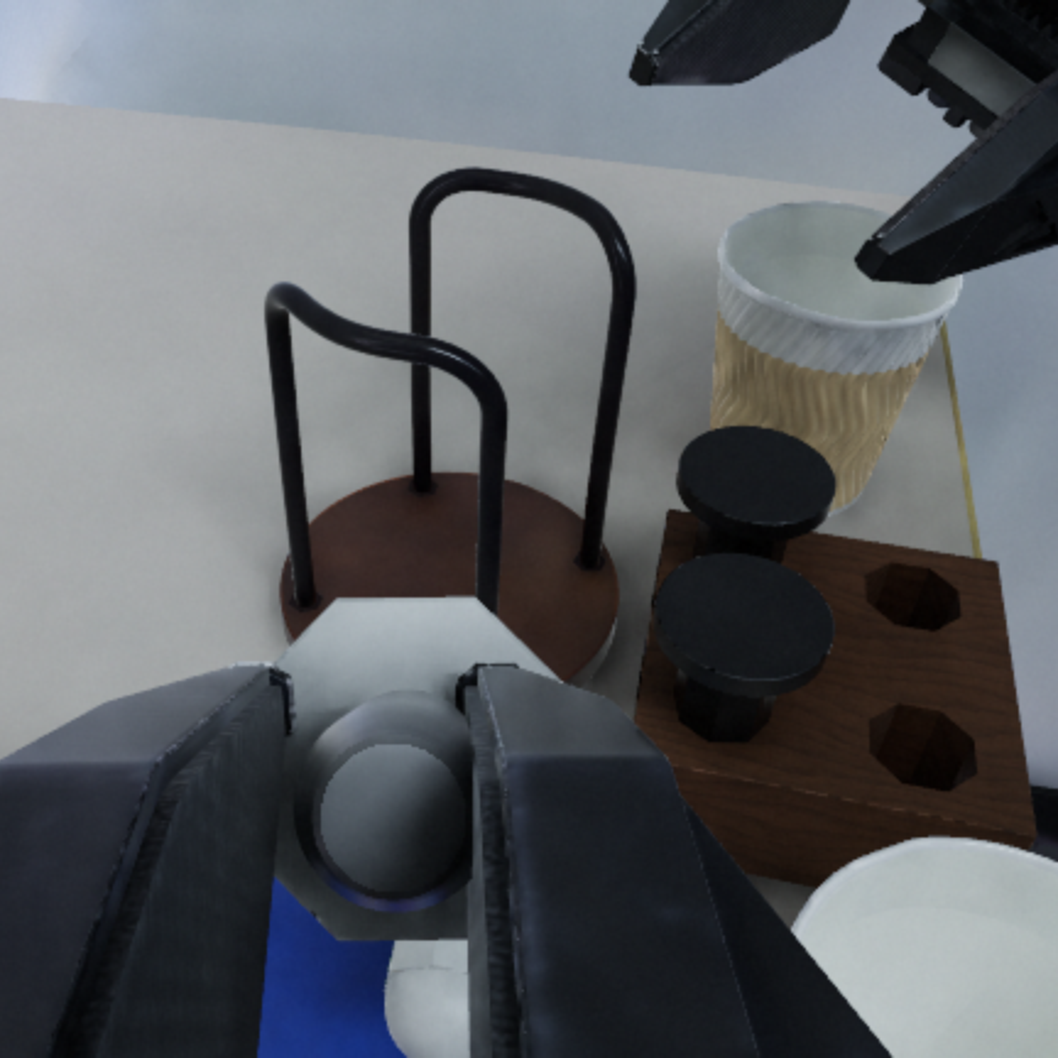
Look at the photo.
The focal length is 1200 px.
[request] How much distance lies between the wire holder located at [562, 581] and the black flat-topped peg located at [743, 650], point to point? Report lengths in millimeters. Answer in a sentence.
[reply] The segment joining the wire holder located at [562, 581] and the black flat-topped peg located at [743, 650] has a length of 108mm.
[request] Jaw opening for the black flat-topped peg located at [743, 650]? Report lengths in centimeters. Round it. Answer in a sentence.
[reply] The black flat-topped peg located at [743, 650] is roughly 4cm across.
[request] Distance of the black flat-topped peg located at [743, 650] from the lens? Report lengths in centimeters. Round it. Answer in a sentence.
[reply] The black flat-topped peg located at [743, 650] is at a depth of 27cm.
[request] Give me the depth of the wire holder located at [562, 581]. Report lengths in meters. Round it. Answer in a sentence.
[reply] The camera is separated from the wire holder located at [562, 581] by 0.37m.
